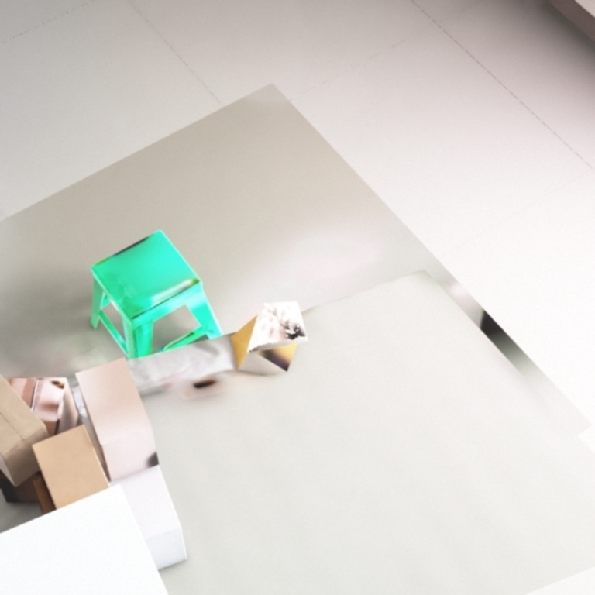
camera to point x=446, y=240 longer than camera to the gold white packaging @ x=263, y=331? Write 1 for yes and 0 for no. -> 1
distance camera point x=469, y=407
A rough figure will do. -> 11 feet.
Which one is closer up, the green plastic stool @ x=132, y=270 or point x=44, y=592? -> Point x=44, y=592.
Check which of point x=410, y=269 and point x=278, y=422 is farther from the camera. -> Point x=410, y=269.
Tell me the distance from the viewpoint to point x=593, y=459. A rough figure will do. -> 10 feet.
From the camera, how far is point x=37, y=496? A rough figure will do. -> 10 feet.
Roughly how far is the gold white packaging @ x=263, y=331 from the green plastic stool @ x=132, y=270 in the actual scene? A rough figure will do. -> 2 feet.
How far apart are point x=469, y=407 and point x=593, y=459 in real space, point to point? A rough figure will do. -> 1 foot.
